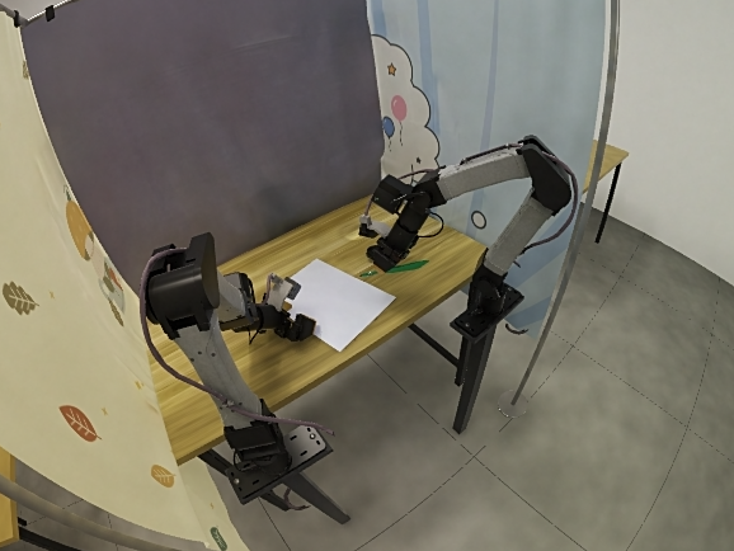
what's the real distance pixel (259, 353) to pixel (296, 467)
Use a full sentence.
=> The vector from pixel (259, 353) to pixel (296, 467) has a length of 12.1 inches.
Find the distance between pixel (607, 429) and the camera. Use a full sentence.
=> In camera coordinates, pixel (607, 429) has a depth of 43.2 inches.
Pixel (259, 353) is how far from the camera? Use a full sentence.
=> The distance from the camera to pixel (259, 353) comes out to 30.0 inches.
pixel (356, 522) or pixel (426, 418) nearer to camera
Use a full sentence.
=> Comparing how far pixel (356, 522) and pixel (426, 418) are from the camera, the nearer is pixel (356, 522).
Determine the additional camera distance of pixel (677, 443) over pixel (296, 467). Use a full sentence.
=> Depth-wise, pixel (677, 443) exceeds pixel (296, 467) by 15.0 inches.
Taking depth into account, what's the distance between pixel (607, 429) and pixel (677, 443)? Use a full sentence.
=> The distance of pixel (607, 429) from pixel (677, 443) is about 16.6 inches.
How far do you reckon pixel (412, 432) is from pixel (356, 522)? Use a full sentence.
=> Between pixel (412, 432) and pixel (356, 522), the distance is 17.6 inches.
